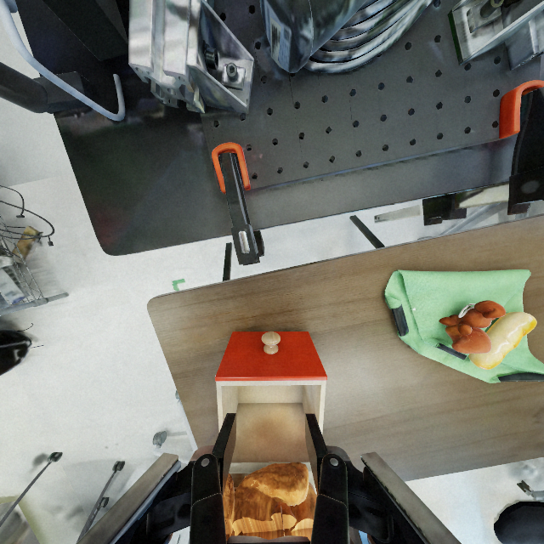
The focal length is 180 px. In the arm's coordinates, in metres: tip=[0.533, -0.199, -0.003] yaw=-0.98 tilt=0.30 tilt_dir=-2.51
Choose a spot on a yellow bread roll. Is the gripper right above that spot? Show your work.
Yellow bread roll: pixel (512, 325)
Spot straight below the gripper: (270, 379)
Gap right in the picture ~ 0.342 m
Gap up in the picture ~ 0.018 m
Picture right, in the arm's axes = (cos(yaw), sin(yaw)) = (cos(-0.98), sin(-0.98)) = (0.557, -0.830)
Picture up, in the arm's axes = (-sin(yaw), cos(yaw)) = (0.830, 0.557)
Move = gap right * picture right + gap up * picture up = 0.342 * (0.557, -0.830) + 0.018 * (0.830, 0.557) = (0.205, -0.274) m
Target = tip + move = (0.533, -0.199) + (0.205, -0.274) = (0.738, -0.473) m
Distance to move = sqrt(0.205**2 + (-0.274)**2) = 0.342 m
Lined up (within 0.02 m)? 0.342 >= 0.02, so no
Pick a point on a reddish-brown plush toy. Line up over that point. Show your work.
Reddish-brown plush toy: pixel (467, 327)
Spot straight below the gripper: (270, 379)
Gap right in the picture ~ 0.252 m
Gap up in the picture ~ 0.029 m
Picture right, in the arm's axes = (cos(yaw), sin(yaw)) = (cos(-0.98), sin(-0.98)) = (0.557, -0.830)
Picture up, in the arm's axes = (-sin(yaw), cos(yaw)) = (0.830, 0.557)
Move = gap right * picture right + gap up * picture up = 0.252 * (0.557, -0.830) + 0.029 * (0.830, 0.557) = (0.164, -0.193) m
Target = tip + move = (0.533, -0.199) + (0.164, -0.193) = (0.697, -0.392) m
Distance to move = sqrt(0.164**2 + (-0.193)**2) = 0.253 m
Already lined up (within 0.02 m)? 0.253 >= 0.02, so no
